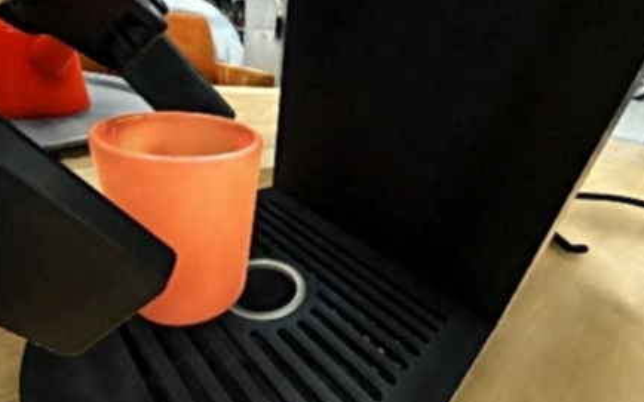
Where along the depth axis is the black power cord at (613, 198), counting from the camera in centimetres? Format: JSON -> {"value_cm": 26.4}
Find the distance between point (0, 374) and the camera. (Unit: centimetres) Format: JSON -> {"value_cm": 9.7}
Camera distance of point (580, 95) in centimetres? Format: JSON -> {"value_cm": 7.6}
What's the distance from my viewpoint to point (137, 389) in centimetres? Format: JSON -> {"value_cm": 7.1}
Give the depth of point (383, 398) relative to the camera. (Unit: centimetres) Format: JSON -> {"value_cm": 7.7}
